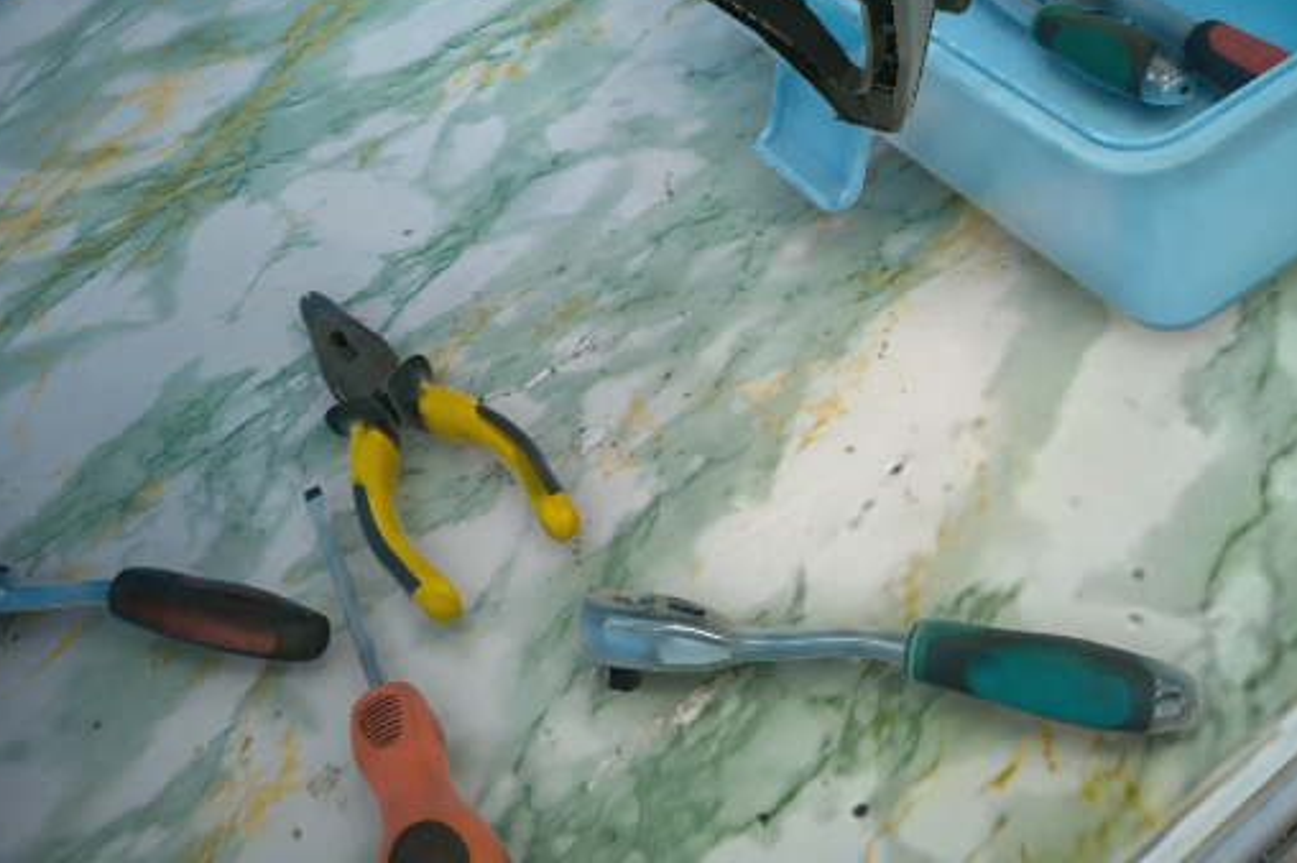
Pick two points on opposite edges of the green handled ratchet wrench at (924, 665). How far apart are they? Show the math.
Real size ≈ 14.9 cm
Endpoints: (574, 636), (1197, 688)
Size in the image = √((1197 - 574)² + (688 - 636)²) = 625 px
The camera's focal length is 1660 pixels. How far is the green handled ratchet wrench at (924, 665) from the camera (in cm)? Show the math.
Depth = focal length · real size / size in the image = 1660 · 14.9 / 625 = 39.6 cm
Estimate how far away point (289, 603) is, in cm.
45.6
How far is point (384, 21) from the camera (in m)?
0.695
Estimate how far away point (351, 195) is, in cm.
61.2
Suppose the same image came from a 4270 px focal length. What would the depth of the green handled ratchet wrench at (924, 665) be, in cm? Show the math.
Depth = focal length · real size / size in the image = 4270 · 14.9 / 625 = 101.8 cm
